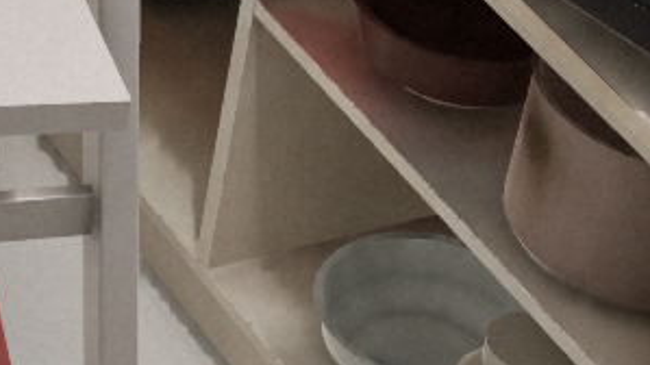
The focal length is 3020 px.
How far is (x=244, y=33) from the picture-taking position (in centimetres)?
303.5

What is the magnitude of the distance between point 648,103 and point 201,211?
95.4 centimetres

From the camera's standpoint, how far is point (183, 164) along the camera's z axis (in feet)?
10.998

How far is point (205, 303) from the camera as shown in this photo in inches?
129.41

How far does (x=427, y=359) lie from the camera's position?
314.1cm

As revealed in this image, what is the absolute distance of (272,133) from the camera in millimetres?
3134

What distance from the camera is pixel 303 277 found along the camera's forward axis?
3.224 metres

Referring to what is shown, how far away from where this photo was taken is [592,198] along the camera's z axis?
2632mm

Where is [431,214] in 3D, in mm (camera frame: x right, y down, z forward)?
(118, 35, 3347)

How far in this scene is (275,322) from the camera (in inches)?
124.18

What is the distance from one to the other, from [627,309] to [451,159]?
248 mm

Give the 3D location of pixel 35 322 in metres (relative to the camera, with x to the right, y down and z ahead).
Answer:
(-0.311, 0.151, 3.270)

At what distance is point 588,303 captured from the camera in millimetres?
2695

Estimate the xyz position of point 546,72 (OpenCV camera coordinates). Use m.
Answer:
(0.203, -0.100, 2.759)
